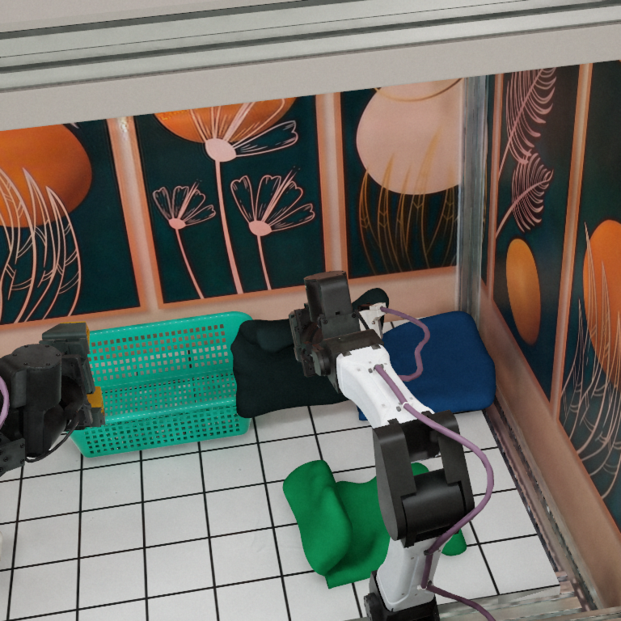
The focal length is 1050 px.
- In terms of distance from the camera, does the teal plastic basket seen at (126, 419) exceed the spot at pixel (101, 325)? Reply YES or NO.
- NO
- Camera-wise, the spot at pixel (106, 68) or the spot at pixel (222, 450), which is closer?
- the spot at pixel (106, 68)
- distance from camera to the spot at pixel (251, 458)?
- 5.8 feet
